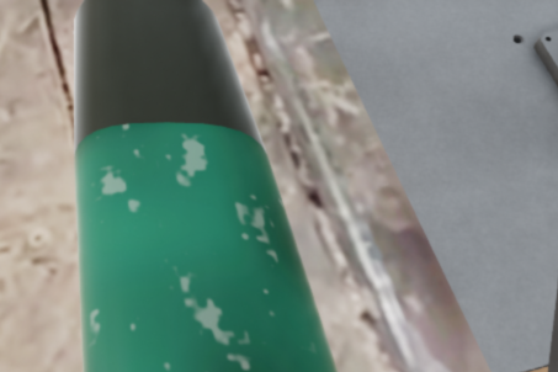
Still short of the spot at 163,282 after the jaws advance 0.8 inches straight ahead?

yes

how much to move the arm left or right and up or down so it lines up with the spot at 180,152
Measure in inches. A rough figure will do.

0 inches to the left / 1 inch up

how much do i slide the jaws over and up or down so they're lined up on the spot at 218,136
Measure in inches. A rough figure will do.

0 inches to the right / 1 inch up

